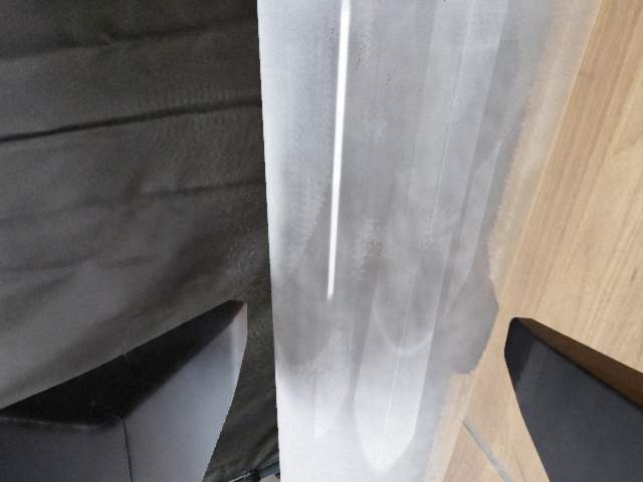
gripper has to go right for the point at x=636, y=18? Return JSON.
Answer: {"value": true}
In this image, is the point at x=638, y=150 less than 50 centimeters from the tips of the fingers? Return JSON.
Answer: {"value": true}
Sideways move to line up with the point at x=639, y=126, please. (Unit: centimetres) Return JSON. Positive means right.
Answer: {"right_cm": 21.2}
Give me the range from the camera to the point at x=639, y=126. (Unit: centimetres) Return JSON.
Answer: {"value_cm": 34.6}
